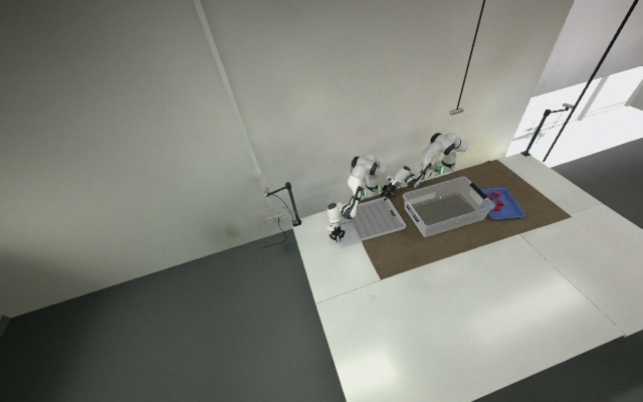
width of the clear plastic box located at (x=431, y=207) (metres)	0.4
true distance the blue tray located at (x=505, y=197) to the clear plastic box located at (x=431, y=207) (metres)	0.6
